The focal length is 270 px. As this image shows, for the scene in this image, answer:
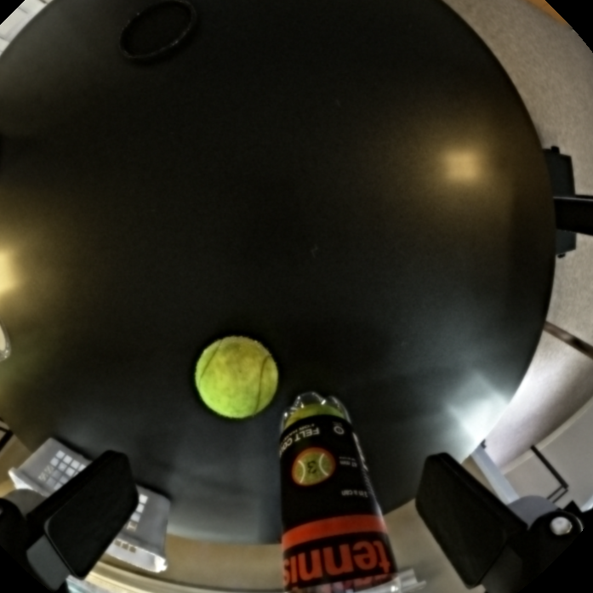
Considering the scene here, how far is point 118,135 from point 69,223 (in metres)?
0.101

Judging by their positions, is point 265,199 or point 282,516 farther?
point 265,199

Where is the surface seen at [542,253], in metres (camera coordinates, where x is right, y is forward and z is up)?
(0.319, 0.237, 0.050)

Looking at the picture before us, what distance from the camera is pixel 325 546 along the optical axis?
10.3cm

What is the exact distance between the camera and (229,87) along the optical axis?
0.554ft

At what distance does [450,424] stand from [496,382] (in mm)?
88

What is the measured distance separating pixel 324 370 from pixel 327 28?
0.333m

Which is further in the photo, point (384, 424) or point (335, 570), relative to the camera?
point (384, 424)

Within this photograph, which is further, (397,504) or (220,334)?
(397,504)

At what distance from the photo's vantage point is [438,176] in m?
0.204

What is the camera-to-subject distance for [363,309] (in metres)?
0.237

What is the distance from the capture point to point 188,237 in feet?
0.677

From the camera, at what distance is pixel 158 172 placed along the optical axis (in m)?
0.187

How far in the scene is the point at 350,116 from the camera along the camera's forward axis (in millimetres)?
185

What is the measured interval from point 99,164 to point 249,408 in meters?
0.253

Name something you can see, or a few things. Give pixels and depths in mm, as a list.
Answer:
- tennis ball can (322, 561): 93 mm
- black round lid (170, 26): 136 mm
- green ball (245, 391): 180 mm

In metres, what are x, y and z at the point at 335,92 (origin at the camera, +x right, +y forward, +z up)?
(0.035, 0.177, 0.172)

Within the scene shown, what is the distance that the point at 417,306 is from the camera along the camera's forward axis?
241 millimetres
